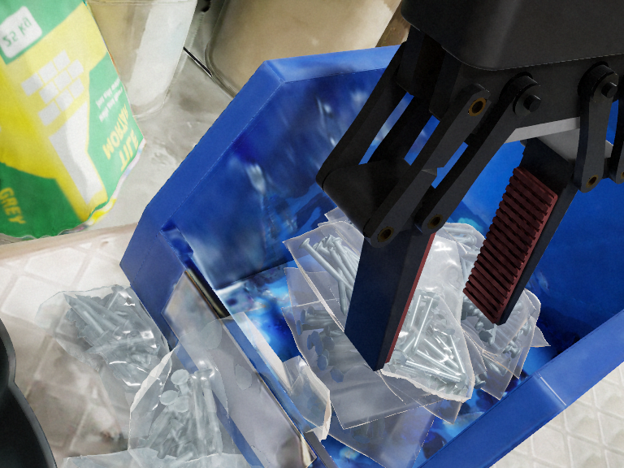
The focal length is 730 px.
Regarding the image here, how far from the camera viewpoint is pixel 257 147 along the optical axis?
0.282 m

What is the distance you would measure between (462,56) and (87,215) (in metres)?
1.378

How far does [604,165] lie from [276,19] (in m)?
1.787

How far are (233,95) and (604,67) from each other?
1986mm

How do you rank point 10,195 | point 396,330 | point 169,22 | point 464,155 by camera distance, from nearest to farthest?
1. point 464,155
2. point 396,330
3. point 10,195
4. point 169,22

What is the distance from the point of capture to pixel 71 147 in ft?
4.755

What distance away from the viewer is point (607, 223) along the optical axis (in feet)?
1.330

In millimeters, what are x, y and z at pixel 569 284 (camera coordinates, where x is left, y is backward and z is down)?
(-152, -431, 30)

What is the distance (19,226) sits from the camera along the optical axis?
1.479 meters

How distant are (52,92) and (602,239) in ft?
4.091

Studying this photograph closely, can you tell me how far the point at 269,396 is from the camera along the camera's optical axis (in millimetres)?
257

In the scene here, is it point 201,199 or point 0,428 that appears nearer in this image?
point 0,428

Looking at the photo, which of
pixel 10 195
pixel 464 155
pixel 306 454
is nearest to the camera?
pixel 464 155

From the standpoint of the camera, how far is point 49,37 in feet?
4.701

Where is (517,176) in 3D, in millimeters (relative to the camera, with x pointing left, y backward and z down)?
(-80, -285, -22)

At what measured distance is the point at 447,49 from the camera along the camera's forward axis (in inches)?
7.76

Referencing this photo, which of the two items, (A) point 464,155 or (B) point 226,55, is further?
(B) point 226,55

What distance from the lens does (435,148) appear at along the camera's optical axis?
0.680 feet

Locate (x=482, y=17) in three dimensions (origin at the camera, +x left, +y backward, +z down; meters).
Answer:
(-0.043, -0.184, -0.055)

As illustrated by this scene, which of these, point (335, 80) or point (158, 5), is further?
point (158, 5)

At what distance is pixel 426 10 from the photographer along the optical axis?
0.657 ft

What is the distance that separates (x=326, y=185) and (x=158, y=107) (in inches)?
70.86

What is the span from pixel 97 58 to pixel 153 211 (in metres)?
1.400
